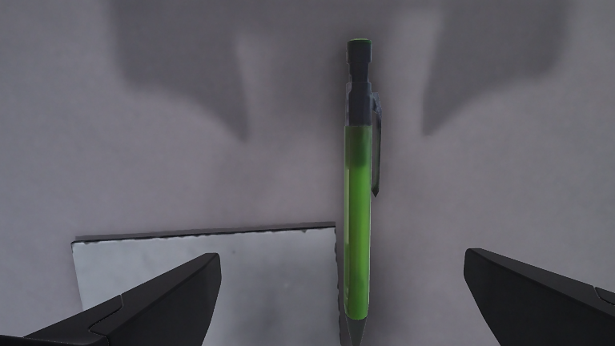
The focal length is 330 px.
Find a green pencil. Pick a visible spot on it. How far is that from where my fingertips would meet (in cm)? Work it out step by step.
Where the fingertips would meet: at (341, 266), depth ≈ 10.9 cm
Green pencil: at (354, 279), depth ≈ 15.9 cm
Forward = object depth - fingertip depth = 15.9 - 10.9 = 5.0 cm
Right of the fingertips ≈ 1.1 cm
Down from the fingertips ≈ 2.0 cm
Straight-line distance = sqrt(forward^2 + right^2 + down^2) = sqrt(5.0^2 + 1.1^2 + 2.0^2) = 5.5 cm
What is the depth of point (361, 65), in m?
0.139
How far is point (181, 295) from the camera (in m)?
0.080
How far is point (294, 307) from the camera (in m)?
0.171
